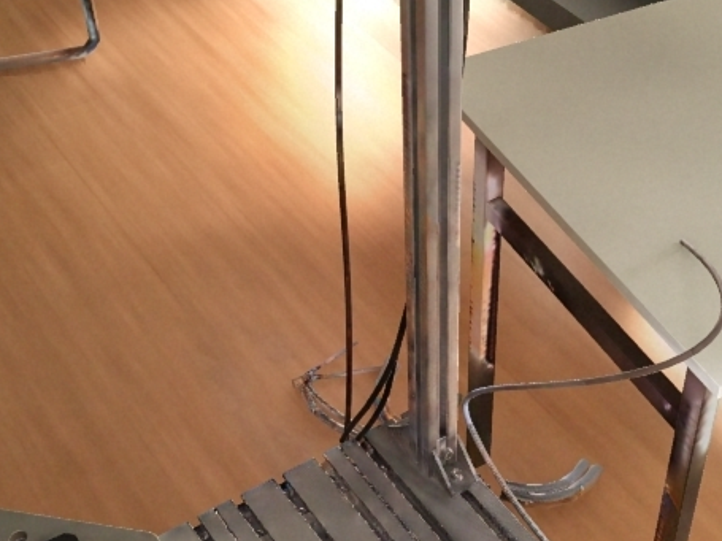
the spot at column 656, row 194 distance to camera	140 centimeters
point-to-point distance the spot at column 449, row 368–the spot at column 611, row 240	39 centimeters
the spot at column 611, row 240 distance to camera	135 centimeters
